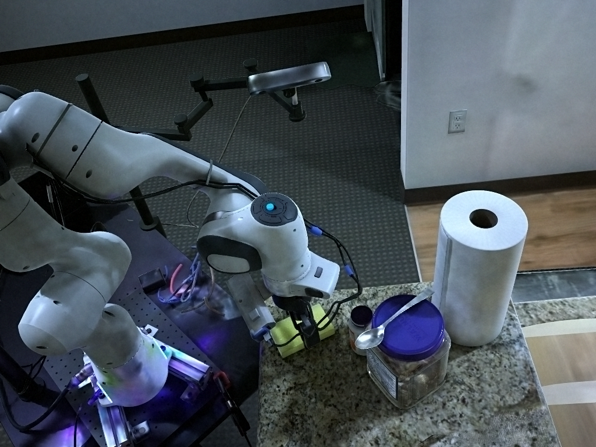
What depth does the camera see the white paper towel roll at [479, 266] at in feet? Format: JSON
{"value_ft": 3}
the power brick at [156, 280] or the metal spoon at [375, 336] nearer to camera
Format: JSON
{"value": "metal spoon"}
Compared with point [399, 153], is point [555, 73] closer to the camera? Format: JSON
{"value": true}
